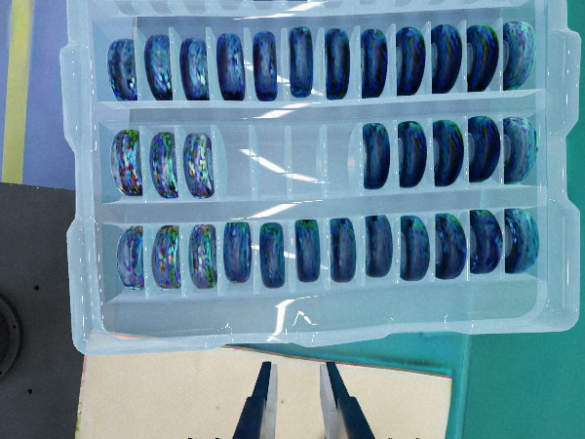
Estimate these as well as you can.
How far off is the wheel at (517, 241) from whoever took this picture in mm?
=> 246 mm, roughly.
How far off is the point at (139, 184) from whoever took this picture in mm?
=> Looks like 251 mm.
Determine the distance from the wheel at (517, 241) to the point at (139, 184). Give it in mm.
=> Approximately 241 mm.
